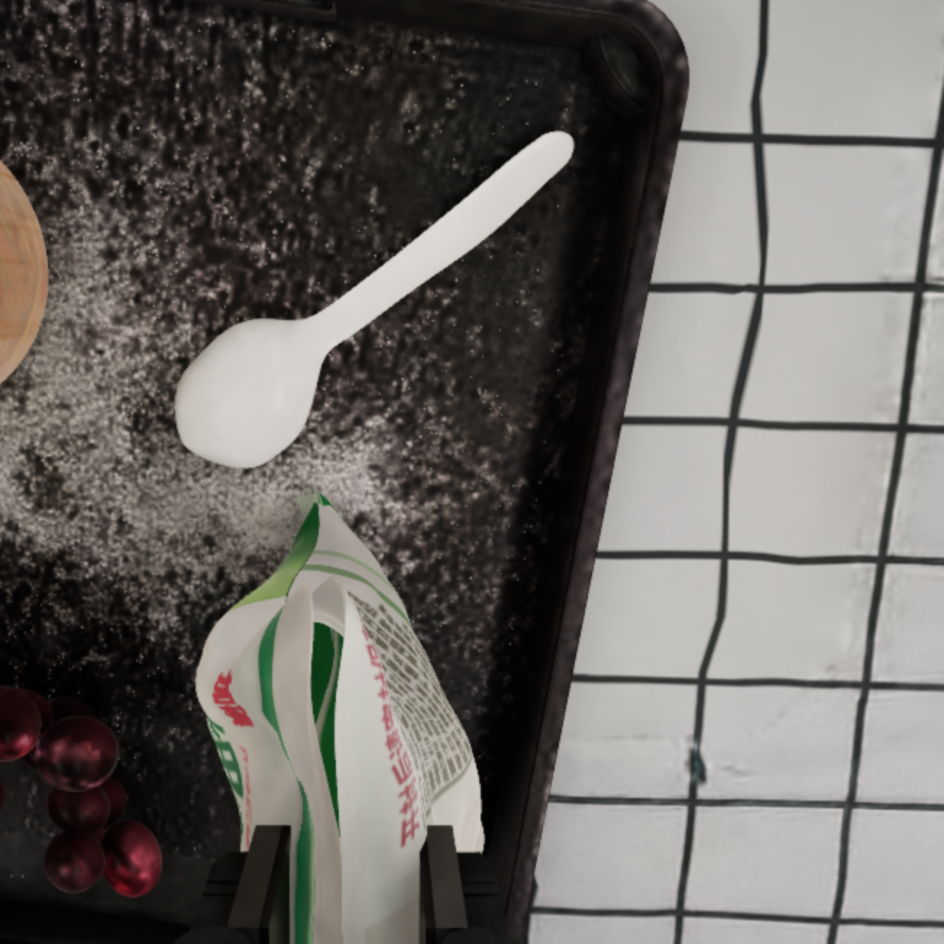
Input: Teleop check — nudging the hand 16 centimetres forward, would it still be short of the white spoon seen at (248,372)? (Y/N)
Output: N
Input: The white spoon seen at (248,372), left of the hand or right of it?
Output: The white spoon seen at (248,372)? left.
